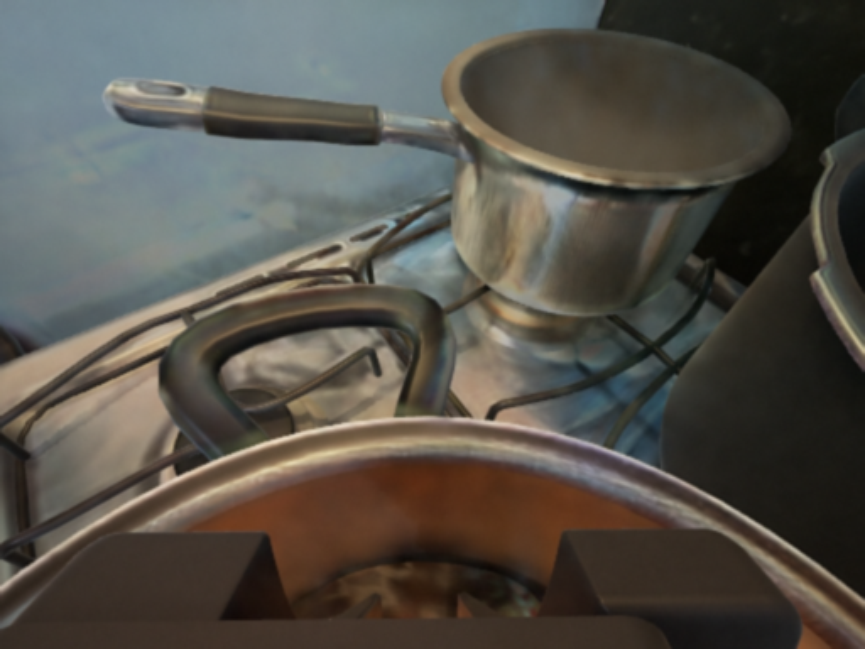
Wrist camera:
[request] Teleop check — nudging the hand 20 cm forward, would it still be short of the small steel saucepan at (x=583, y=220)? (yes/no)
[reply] No.
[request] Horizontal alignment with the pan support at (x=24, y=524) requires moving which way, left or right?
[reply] I'm going with left.
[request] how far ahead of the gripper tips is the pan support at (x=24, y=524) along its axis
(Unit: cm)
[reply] Around 8.0 cm forward.
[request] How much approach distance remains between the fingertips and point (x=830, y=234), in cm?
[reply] Roughly 1.4 cm.
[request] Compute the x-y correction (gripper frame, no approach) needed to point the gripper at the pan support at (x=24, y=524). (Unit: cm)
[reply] Move the gripper 20.6 cm to the left and 3.7 cm down.
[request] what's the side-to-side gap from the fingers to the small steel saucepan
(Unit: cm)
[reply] I'd say 8.0 cm to the right.
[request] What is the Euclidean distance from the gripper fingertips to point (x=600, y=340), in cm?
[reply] The gap is 22.7 cm.
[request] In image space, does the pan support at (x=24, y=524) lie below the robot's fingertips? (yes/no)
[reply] No.
